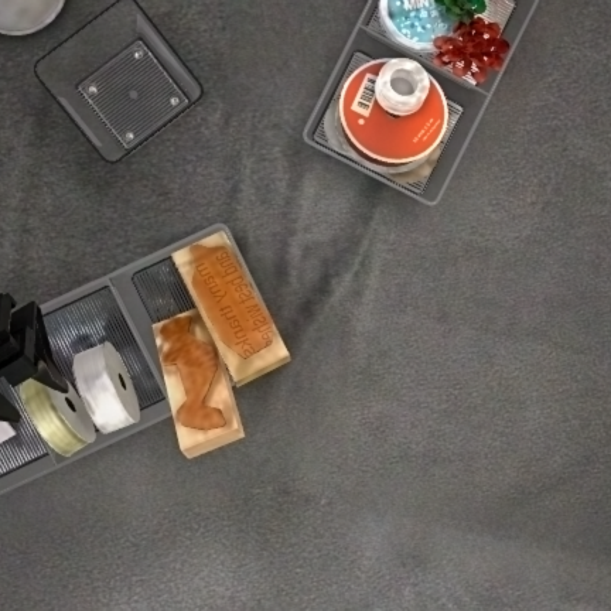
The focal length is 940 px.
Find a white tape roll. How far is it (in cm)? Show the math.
Position in the image: (98, 389)
Edges: (90, 349), (121, 428)
Size in the image = √((121 - 90)² + (428 - 349)²) = 85 px
Actual size ≈ 7.3 cm
Depth = focal length · actual size / size in the image = 940 · 7.3 / 85 = 80.7 cm
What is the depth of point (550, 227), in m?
0.90
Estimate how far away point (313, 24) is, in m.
0.86
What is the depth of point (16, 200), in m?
0.84
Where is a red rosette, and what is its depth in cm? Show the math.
Position in the image: (467, 48)
Edges: (457, 76), (483, 18)
Size in the image = √((483 - 457)² + (76 - 18)²) = 64 px
Actual size ≈ 5.4 cm
Depth = focal length · actual size / size in the image = 940 · 5.4 / 64 = 79.3 cm
